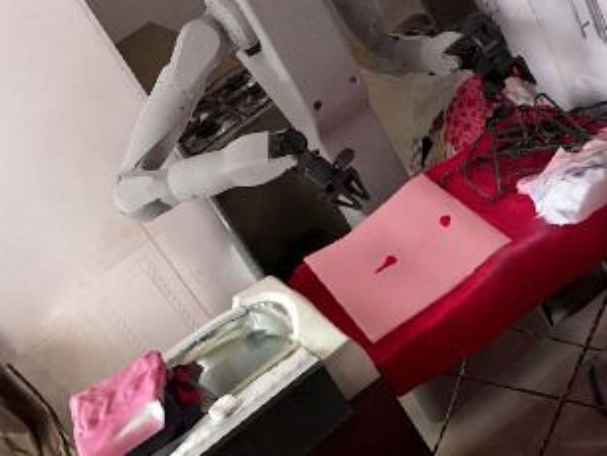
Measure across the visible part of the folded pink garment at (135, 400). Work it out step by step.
True size ≈ 23.5 cm
Endpoints: (75, 440), (172, 376)
Size in pixels = sqrt((172 - 75)^2 + (440 - 376)^2) = 116 px
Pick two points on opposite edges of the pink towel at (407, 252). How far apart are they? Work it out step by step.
True size ≈ 38.8 cm
Endpoints: (339, 303), (467, 208)
Size in pixels = sqrt((467 - 339)^2 + (303 - 208)^2) = 159 px
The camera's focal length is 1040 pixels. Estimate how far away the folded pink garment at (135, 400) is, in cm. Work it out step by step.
Distance = focal length * true size / size in pixels = 1040 * 23.5 / 116 = 210.7 cm
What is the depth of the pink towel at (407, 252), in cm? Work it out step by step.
Distance = focal length * true size / size in pixels = 1040 * 38.8 / 159 = 253.8 cm
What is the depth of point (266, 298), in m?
2.510
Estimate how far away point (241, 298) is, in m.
2.601
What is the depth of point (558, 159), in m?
2.496
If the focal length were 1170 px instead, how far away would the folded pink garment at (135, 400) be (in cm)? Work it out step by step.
Distance = focal length * true size / size in pixels = 1170 * 23.5 / 116 = 237.0 cm
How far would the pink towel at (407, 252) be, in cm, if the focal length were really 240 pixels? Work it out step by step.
Distance = focal length * true size / size in pixels = 240 * 38.8 / 159 = 58.6 cm
